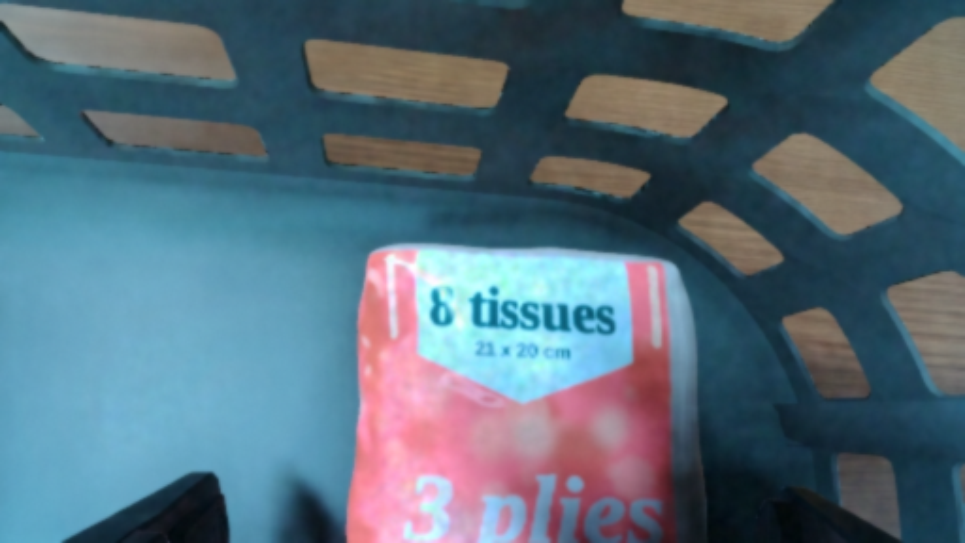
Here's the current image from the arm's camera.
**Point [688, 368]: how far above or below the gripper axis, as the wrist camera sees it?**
Up 1.8 centimetres.

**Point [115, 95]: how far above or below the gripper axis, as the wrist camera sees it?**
Up 6.0 centimetres.

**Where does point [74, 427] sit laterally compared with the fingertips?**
Left 7.8 centimetres.

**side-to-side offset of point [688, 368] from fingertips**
Right 3.1 centimetres.

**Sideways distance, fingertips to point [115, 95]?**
Left 5.3 centimetres.

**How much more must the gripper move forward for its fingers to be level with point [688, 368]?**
Roughly 1.2 centimetres.

